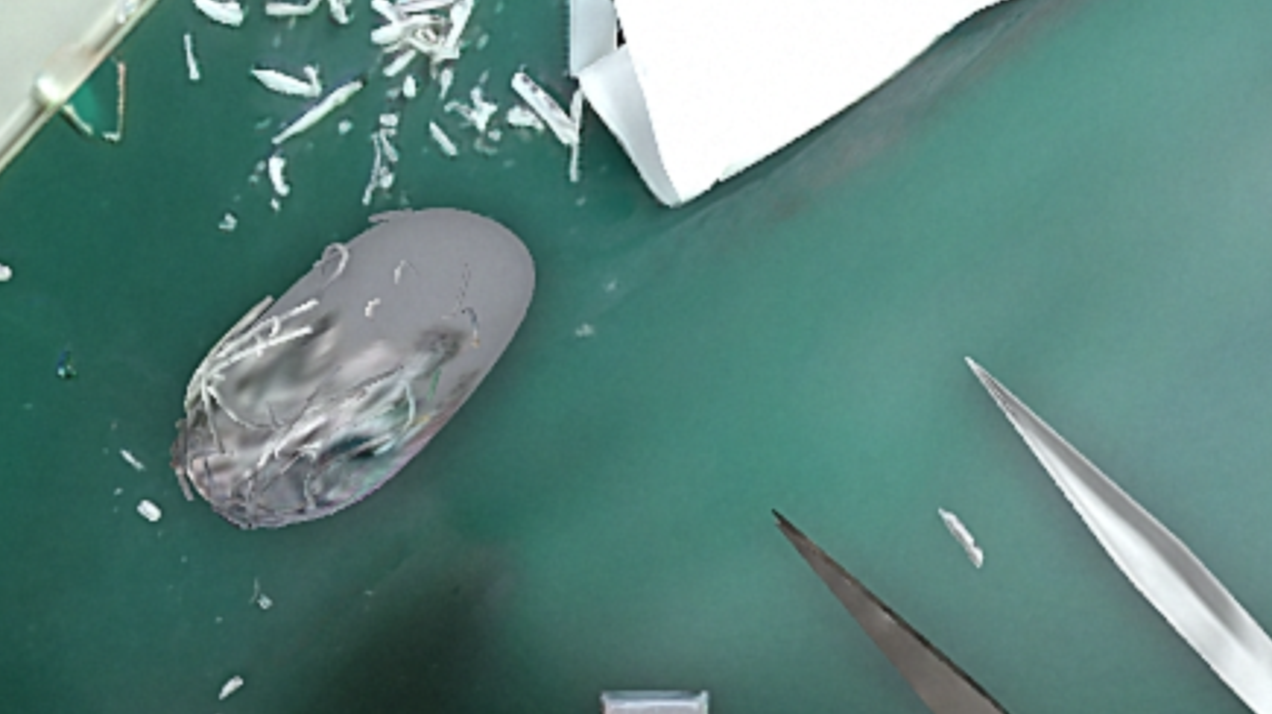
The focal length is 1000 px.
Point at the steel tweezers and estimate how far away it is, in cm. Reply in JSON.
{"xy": [1174, 598], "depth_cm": 16.6}
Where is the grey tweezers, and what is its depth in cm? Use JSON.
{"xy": [945, 697], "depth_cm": 16.9}
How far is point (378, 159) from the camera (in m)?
0.157
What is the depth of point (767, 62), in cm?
14.6
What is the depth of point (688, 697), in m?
0.173
